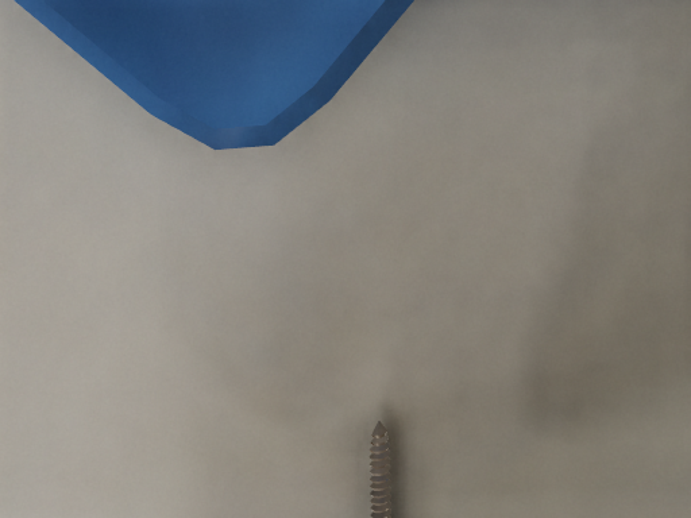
I need the actual distance from the spot at (598,60) to the spot at (589,478), not the on-screen one.
(A) 51 mm
(B) 107 mm
(C) 74 mm
Answer: (A)
Find the real distance, not the image one, between the spot at (204,167) and the spot at (270,279).
(A) 15 mm
(B) 28 mm
(C) 53 mm
(D) 98 mm
Answer: (A)
Work out how far the spot at (398,498) is from the spot at (585,495).
Answer: 24 mm
Can you tell how far the spot at (204,167) is from the camera?
(A) 96 mm
(B) 57 mm
(C) 161 mm
(D) 34 mm
Answer: (A)
How far is the spot at (398,498) from where the picture was taken?
(A) 105 mm
(B) 65 mm
(C) 170 mm
(D) 40 mm
Answer: (A)
Looking at this photo, what's the depth of the spot at (270,279)?
(A) 154 mm
(B) 99 mm
Answer: (B)
depth from camera for the spot at (598,60)
(A) 94 mm
(B) 53 mm
Answer: (A)
Work out how far the spot at (375,398) is from the camera's viewpoint.
(A) 173 mm
(B) 60 mm
(C) 102 mm
Answer: (C)
